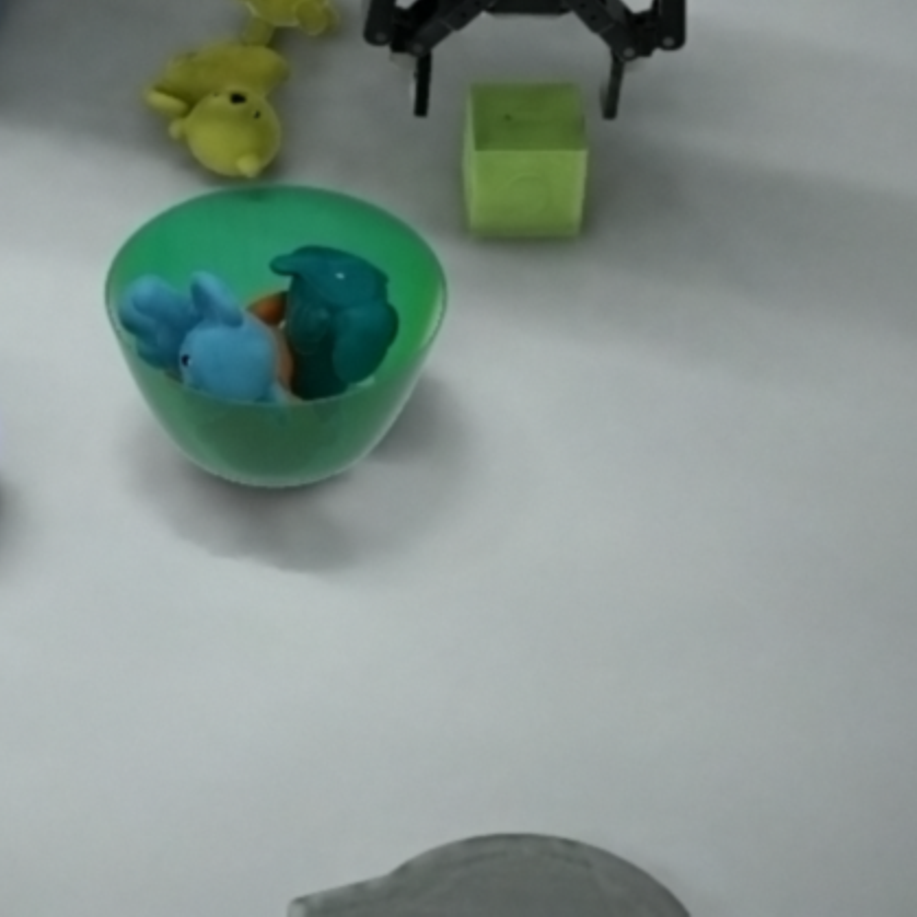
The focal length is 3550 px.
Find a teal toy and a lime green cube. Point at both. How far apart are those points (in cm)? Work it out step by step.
Teal toy: at (324, 333), depth ≈ 158.6 cm
Lime green cube: at (526, 178), depth ≈ 170.4 cm
Difference in the image plane ≈ 12.4 cm
Depth difference = 170.4 − 158.6 = 11.8 cm
Distance = √(difference in the image plane² + depth difference²) = √(12.4² + 11.8²) = 17.1 cm
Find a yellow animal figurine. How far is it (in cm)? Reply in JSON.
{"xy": [228, 108], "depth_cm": 173.8}
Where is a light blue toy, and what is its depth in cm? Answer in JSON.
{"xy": [191, 340], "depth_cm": 152.3}
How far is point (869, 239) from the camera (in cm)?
173.1
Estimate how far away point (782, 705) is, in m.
1.501
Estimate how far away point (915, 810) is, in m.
1.458
